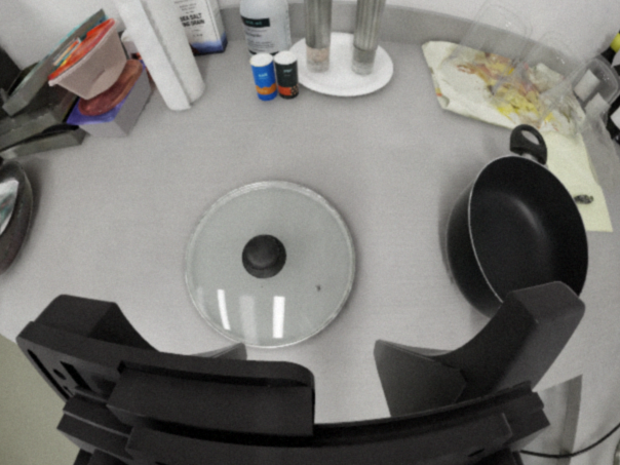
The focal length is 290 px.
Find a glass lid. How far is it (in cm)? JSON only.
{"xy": [272, 243], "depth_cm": 35.7}
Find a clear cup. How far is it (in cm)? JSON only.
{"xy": [489, 50], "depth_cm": 38.9}
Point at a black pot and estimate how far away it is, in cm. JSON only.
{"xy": [494, 247], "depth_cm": 38.8}
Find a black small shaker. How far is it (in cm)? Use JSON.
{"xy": [287, 74], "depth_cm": 46.4}
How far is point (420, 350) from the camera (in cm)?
9.6
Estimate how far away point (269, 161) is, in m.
0.470
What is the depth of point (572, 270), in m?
0.297
